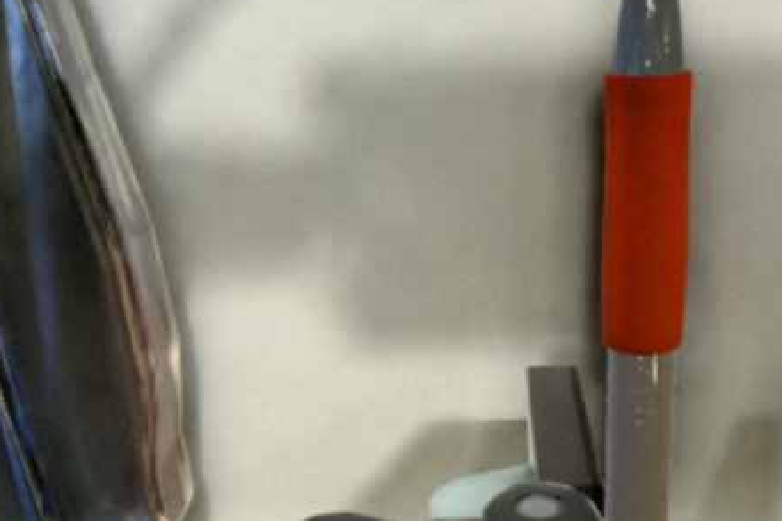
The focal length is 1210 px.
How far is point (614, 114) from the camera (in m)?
0.160
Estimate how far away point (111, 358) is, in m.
0.165
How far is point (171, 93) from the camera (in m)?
0.171
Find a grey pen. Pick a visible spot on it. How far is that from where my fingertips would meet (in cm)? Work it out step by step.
Where the fingertips would meet: pixel (687, 430), depth ~ 16.7 cm
Grey pen: pixel (646, 111), depth ~ 15.7 cm
Ahead = object depth - fingertip depth = 15.7 - 16.7 = -1.0 cm
Right of the fingertips ~ -0.8 cm
Down from the fingertips ~ -4.2 cm
Distance = sqrt(ahead**2 + right**2 + down**2) = sqrt((-1.0)**2 + (-0.8)**2 + (-4.2)**2) = 4.4 cm
